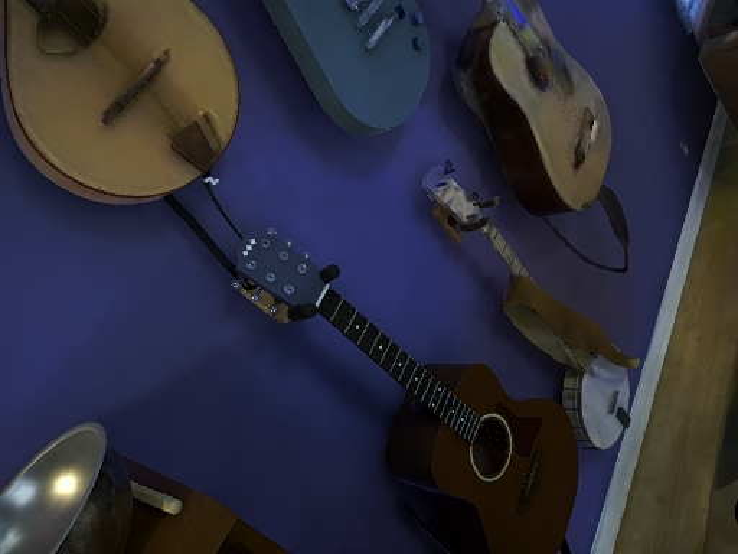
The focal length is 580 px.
What is the distance between the camera and the acoustic guitar at [535, 123]?
49.4 in.
the mandolin at [136, 119] or the banjo at [601, 424] nearer to camera
The mandolin.
Report the depth value at the spot at [626, 544].
66.6 in.
How much farther into the scene does the spot at [417, 80] lie than the spot at [247, 282]?
6.7 in.
Find the distance between the spot at [415, 367] and the camera.
40.1 in.
Checking: how far is the spot at [415, 446] from my camera right now?
42.3 in.
What's the range from the camera to the spot at [23, 62]?
27.7 in.
Depth to the spot at [565, 416], please.
51.9 in.
